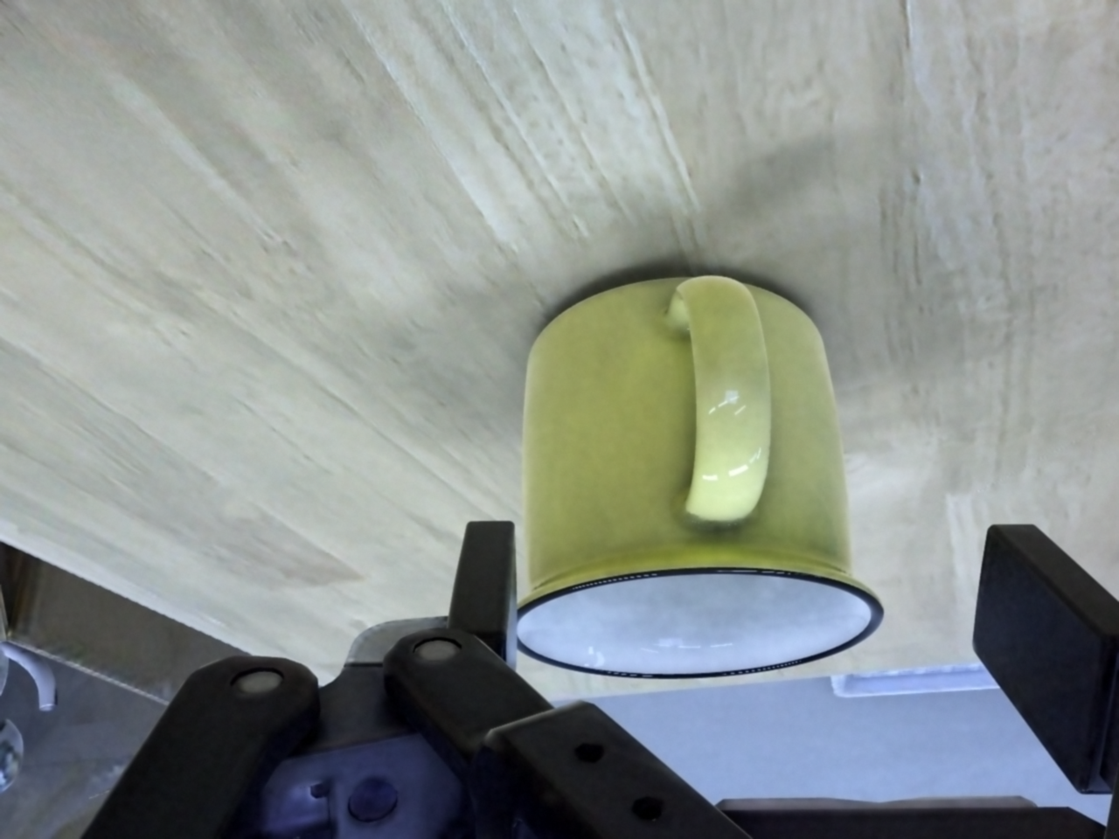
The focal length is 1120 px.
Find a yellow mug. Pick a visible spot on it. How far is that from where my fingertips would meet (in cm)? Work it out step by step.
Where the fingertips would meet: at (738, 560), depth ≈ 17.7 cm
Yellow mug: at (635, 415), depth ≈ 27.1 cm
Ahead = object depth − fingertip depth = 27.1 − 17.7 = 9.4 cm
Right of the fingertips ≈ -1.0 cm
Down from the fingertips ≈ -2.3 cm
Total distance = √(ahead² + right² + down²) = √(9.4² + (-1.0)² + (-2.3)²) = 9.7 cm
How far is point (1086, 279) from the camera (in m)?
0.300
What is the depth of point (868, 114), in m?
0.243
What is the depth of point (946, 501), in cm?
43.6
